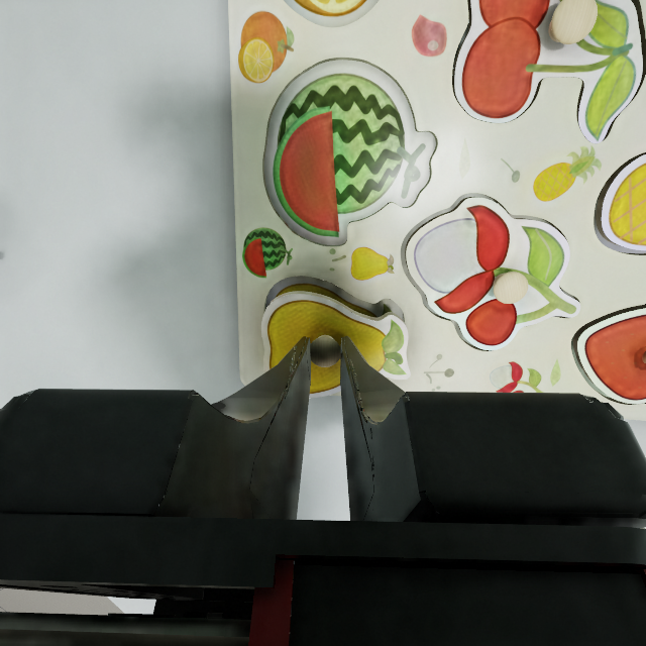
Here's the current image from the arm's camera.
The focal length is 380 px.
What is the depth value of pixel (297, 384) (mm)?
111 mm
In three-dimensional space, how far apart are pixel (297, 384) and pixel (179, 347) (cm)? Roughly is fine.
10 cm
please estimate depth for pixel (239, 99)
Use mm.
140 mm
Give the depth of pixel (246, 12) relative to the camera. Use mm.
130 mm
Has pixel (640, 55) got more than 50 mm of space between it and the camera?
yes
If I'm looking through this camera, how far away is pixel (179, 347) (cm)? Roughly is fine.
19 cm
